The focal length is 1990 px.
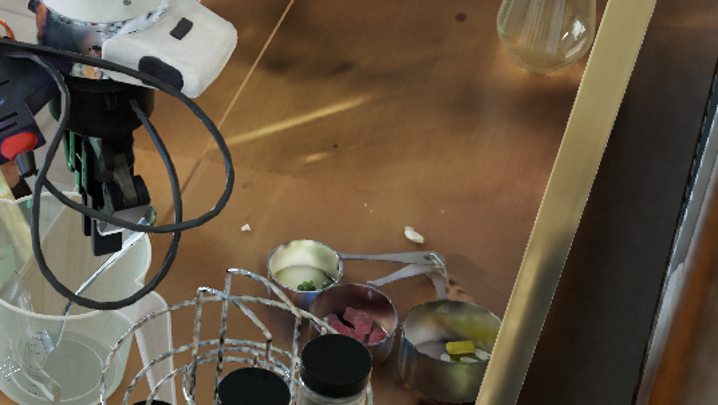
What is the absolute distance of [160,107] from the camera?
5.818 feet

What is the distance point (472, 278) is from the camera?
1652 mm

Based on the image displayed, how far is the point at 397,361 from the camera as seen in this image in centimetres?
156.8

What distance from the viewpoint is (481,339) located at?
1580 millimetres

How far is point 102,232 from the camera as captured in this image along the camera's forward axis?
4.583 ft

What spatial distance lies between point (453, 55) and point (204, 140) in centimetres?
27.8

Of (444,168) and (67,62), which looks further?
(444,168)

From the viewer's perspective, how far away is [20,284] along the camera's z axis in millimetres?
1478

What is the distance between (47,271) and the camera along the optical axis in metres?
1.233

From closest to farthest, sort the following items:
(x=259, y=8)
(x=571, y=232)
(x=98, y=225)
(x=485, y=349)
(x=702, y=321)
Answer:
(x=571, y=232) → (x=98, y=225) → (x=485, y=349) → (x=702, y=321) → (x=259, y=8)

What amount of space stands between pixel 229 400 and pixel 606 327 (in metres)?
0.514

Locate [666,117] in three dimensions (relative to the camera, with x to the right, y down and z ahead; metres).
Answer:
(0.286, -0.079, 1.851)

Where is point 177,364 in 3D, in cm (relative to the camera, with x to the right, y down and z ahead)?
(-14.1, 12.5, 153.7)

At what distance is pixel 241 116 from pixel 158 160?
0.327ft

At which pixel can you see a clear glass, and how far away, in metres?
(544, 23), 1.820 metres

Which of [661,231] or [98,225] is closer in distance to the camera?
[98,225]

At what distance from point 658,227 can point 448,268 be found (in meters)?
0.203

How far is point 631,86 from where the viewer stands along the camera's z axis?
188.2 cm
